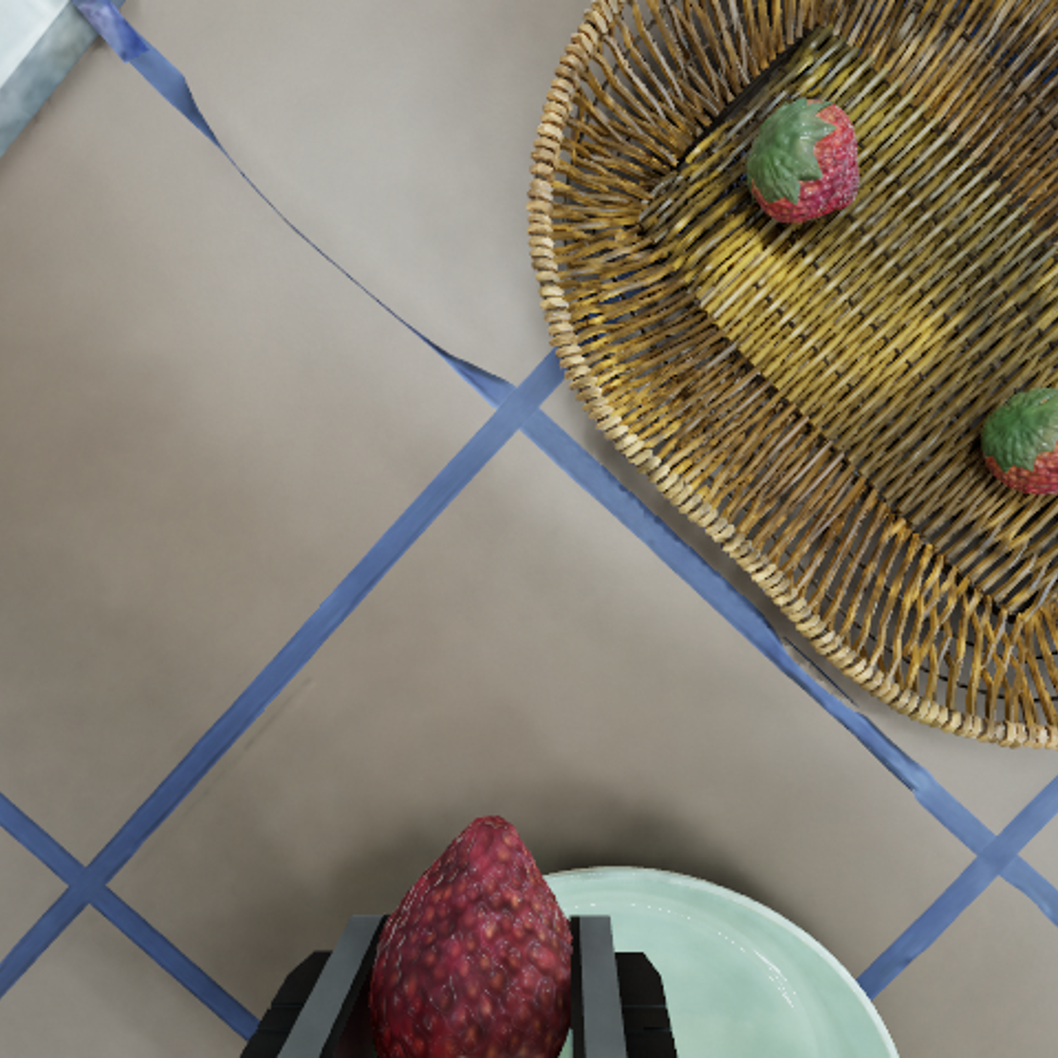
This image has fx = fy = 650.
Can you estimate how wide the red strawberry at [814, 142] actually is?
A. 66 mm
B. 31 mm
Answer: B. 31 mm
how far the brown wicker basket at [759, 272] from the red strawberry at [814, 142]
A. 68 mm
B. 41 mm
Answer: B. 41 mm
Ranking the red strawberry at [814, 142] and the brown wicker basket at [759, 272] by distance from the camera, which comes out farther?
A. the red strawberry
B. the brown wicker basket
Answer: B. the brown wicker basket
